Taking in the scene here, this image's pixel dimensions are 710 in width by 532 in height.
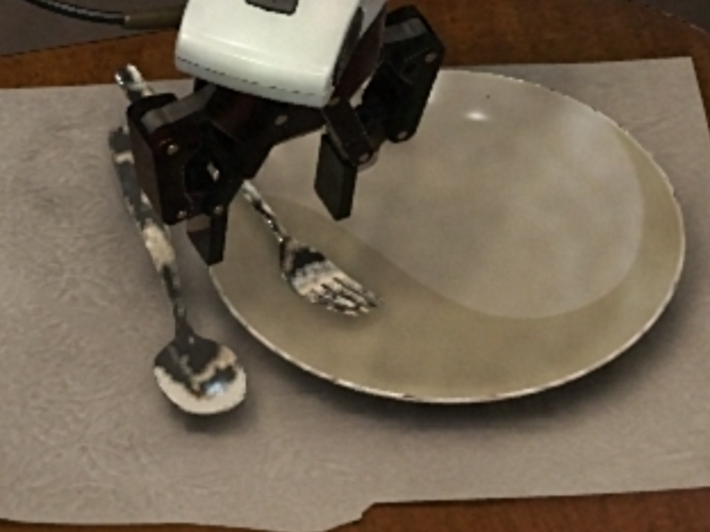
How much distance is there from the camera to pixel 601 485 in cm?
201.9

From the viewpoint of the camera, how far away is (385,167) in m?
2.15

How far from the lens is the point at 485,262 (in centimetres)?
210.8

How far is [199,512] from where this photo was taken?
200.3 centimetres

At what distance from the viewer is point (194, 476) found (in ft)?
6.62

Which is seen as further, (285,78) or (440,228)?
(440,228)

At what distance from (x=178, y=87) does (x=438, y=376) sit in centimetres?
23.7

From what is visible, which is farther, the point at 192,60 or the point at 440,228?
the point at 440,228

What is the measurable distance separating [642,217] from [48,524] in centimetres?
31.8

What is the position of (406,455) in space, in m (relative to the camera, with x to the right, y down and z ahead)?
(0.023, 0.084, 2.030)

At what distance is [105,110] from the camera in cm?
219.1

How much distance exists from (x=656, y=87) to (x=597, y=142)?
0.08 metres

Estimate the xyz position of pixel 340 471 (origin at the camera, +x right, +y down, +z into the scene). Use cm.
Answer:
(-0.6, 9.0, 202.3)

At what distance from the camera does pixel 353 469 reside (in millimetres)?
2024

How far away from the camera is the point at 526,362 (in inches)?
80.94

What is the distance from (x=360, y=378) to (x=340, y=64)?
0.25 m
